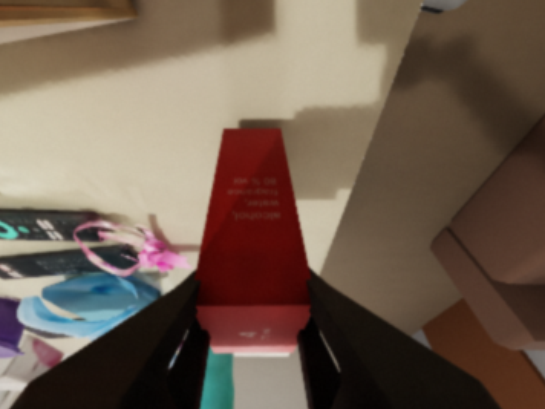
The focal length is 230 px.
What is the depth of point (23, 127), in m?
0.195
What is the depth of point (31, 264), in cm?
32.2
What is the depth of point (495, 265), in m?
1.074
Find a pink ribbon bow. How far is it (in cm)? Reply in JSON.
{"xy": [152, 256], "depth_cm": 28.1}
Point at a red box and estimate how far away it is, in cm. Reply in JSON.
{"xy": [253, 179], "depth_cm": 12.4}
